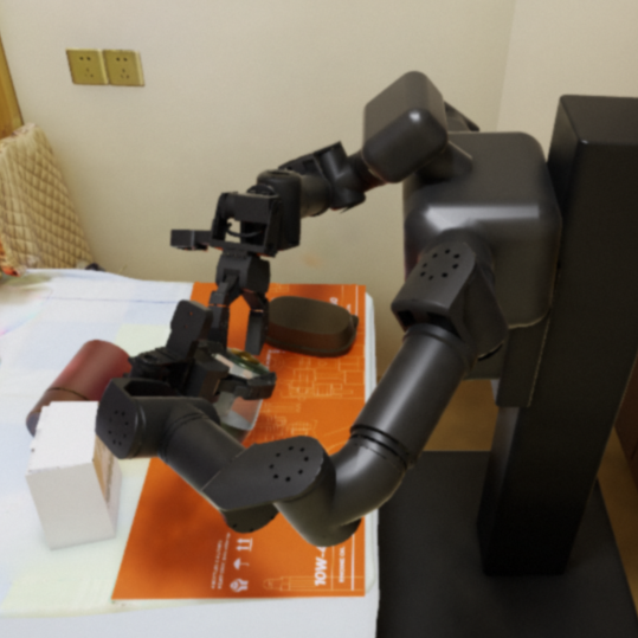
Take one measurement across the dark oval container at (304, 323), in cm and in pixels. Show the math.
Real size ≈ 12.2 cm
Edge pixels: (305, 356), (316, 299)
Size in pixels = sqrt((316 - 305)^2 + (356 - 299)^2) = 58 px
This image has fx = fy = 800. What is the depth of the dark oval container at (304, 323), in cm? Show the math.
Depth = focal length * real size / size in pixels = 800 * 12.2 / 58 = 168.3 cm
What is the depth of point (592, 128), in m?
1.080
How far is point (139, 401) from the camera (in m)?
0.974
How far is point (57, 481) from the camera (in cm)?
112.8
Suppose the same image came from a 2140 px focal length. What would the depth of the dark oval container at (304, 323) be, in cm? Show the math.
Depth = focal length * real size / size in pixels = 2140 * 12.2 / 58 = 450.1 cm
